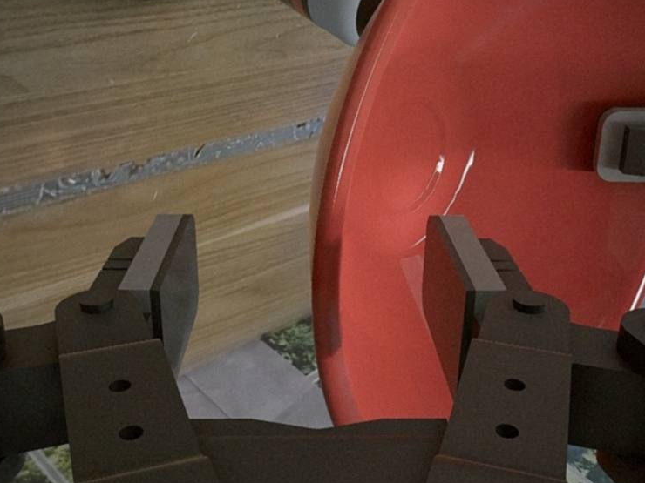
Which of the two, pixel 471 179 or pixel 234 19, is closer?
pixel 471 179

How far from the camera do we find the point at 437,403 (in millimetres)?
214

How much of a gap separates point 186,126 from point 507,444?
1.781 ft

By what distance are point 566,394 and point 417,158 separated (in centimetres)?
14.7

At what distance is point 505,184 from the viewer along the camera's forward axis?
0.247 m

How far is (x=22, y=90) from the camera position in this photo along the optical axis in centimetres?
47.9

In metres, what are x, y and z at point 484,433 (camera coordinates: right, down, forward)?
(0.017, 0.020, 0.079)

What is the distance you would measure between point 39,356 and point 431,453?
0.191 feet

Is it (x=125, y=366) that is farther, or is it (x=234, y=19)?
(x=234, y=19)

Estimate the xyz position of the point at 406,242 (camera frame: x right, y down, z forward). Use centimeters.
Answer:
(2.5, 0.0, 23.3)

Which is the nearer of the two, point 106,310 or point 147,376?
point 147,376

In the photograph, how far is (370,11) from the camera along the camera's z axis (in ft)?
1.368

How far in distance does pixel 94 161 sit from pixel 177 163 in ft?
0.251

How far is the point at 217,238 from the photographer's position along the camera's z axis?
70.4 cm

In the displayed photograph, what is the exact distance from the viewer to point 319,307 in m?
0.138

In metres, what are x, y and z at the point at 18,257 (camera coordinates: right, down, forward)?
(-0.217, 0.011, 0.555)

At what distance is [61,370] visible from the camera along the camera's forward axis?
0.089 m

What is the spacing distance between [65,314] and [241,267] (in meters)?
0.649

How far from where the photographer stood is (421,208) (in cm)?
23.3

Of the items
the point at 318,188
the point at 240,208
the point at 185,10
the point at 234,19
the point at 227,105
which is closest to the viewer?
the point at 318,188

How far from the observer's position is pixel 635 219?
25.0 cm

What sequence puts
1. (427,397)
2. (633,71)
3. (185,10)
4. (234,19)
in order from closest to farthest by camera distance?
(427,397) < (633,71) < (185,10) < (234,19)

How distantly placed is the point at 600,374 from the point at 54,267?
53.3 cm
